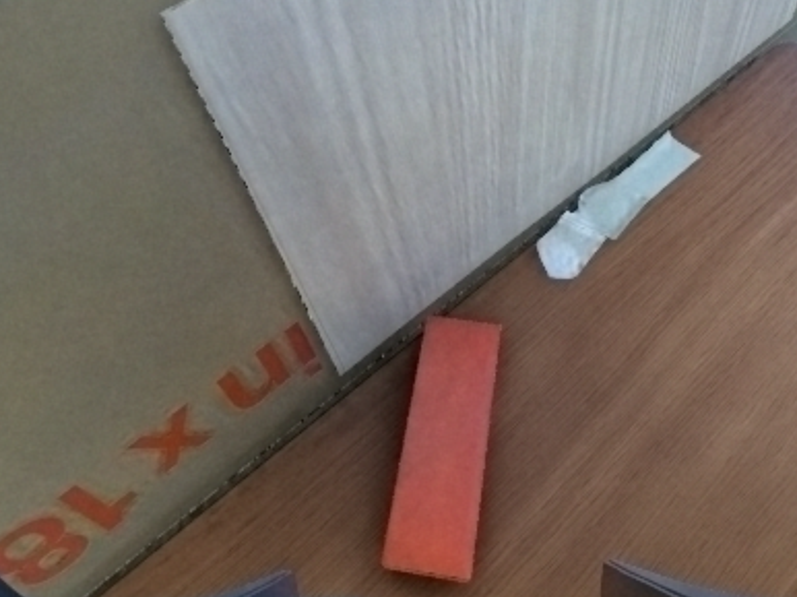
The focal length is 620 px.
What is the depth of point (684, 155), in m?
0.284
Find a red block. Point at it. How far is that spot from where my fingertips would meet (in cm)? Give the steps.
Where the fingertips would meet: pixel (448, 580), depth ≈ 15.1 cm
Red block: pixel (451, 397), depth ≈ 21.7 cm
Ahead = object depth − fingertip depth = 21.7 − 15.1 = 6.6 cm
Right of the fingertips ≈ 0.2 cm
Down from the fingertips ≈ -3.2 cm
Distance = √(ahead² + right² + down²) = √(6.6² + 0.2² + (-3.2)²) = 7.3 cm
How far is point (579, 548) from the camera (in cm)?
20.4
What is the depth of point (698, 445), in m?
0.220
